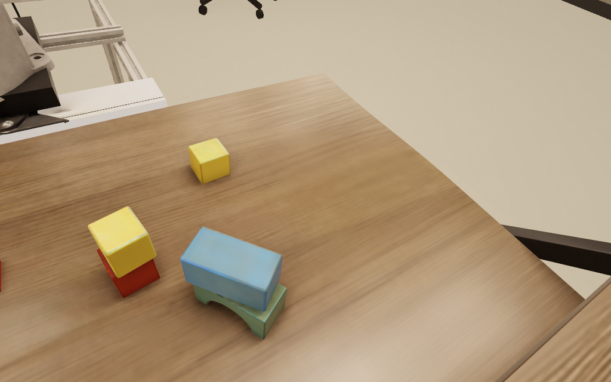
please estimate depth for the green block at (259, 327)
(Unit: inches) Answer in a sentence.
The camera is separated from the green block at (259, 327) by 9.6 inches.
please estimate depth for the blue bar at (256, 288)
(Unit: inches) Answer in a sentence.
The camera is separated from the blue bar at (256, 288) by 8.6 inches.
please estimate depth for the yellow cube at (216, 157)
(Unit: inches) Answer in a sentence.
The camera is separated from the yellow cube at (216, 157) by 13.4 inches.
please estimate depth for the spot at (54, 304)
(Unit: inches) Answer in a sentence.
The camera is separated from the spot at (54, 304) by 10.1 inches.
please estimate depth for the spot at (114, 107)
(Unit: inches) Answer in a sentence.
The camera is separated from the spot at (114, 107) by 17.4 inches.
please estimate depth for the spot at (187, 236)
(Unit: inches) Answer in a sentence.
The camera is separated from the spot at (187, 236) by 12.2 inches.
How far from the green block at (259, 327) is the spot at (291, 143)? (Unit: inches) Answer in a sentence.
In the real scene, the spot at (291, 143) and the green block at (259, 327) are separated by 8.7 inches, point to point.
